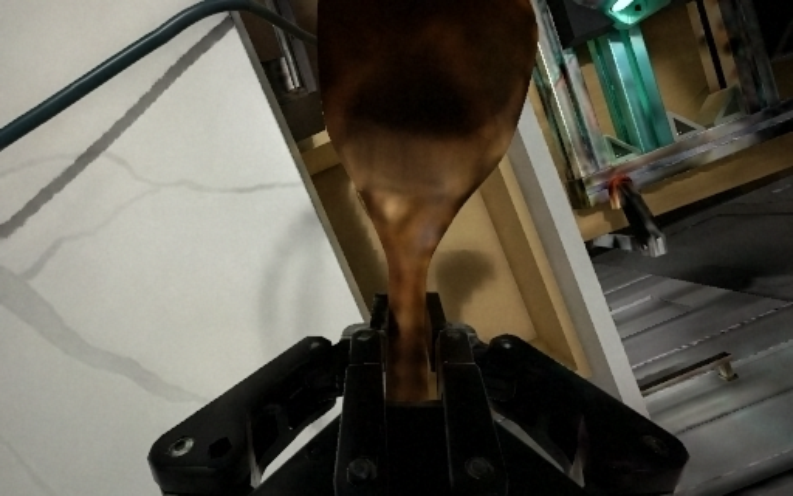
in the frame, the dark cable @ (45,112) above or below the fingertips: above
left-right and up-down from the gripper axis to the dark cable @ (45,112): 0.214 m to the left, 0.101 m up
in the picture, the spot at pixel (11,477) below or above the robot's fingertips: below
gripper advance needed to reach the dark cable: 0.055 m
